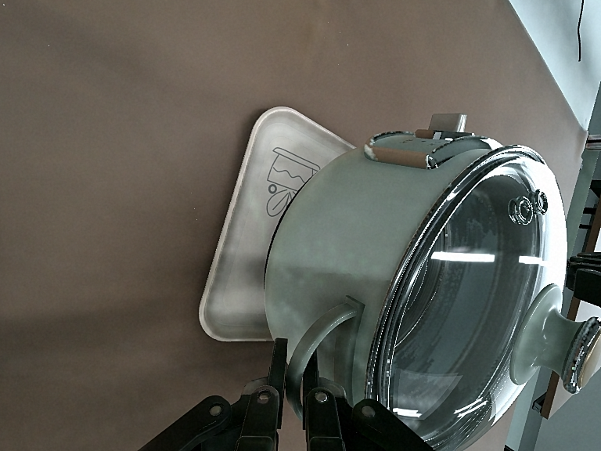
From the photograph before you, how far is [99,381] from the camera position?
0.220 meters

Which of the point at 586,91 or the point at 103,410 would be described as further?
the point at 586,91

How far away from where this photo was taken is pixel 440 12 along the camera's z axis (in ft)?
1.245

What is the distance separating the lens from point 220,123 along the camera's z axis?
23.9 cm

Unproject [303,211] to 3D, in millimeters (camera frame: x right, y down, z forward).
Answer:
(2, -11, 210)

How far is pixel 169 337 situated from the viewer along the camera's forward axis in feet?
0.803

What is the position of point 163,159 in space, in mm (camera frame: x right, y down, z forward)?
(-105, -51, 219)

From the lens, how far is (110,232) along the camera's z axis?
0.680ft

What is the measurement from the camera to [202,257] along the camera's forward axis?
250 mm

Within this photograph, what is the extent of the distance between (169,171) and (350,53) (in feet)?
0.742

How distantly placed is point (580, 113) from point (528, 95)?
0.437m

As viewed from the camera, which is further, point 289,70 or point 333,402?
point 289,70

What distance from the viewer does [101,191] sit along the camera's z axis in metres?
0.200

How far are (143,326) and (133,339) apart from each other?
0.012 m

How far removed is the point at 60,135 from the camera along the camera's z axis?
183 mm

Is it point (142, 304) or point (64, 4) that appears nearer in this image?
point (64, 4)

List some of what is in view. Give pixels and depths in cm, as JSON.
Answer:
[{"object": "clear glass pot lid", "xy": [465, 376], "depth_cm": 15.7}]

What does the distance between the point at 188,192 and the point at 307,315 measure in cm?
13.7
